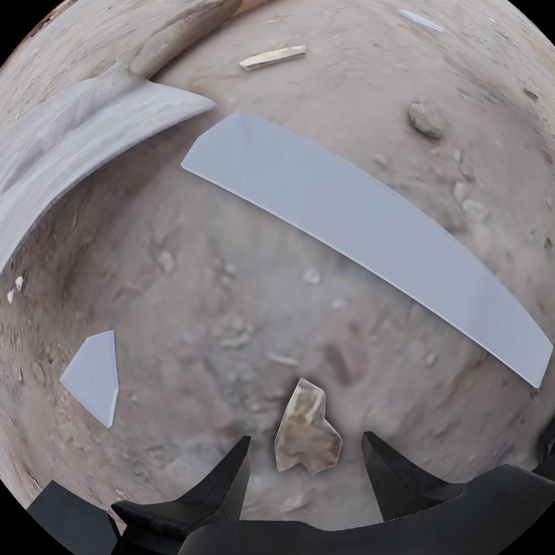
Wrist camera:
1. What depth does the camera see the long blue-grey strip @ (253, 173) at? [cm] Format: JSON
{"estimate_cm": 12.1}
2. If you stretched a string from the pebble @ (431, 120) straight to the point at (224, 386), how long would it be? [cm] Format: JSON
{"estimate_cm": 20.7}
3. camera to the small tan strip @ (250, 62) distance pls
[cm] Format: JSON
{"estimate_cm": 13.1}
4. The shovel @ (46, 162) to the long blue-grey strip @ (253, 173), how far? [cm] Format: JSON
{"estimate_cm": 14.0}
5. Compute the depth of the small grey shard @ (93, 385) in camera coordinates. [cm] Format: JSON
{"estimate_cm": 11.5}
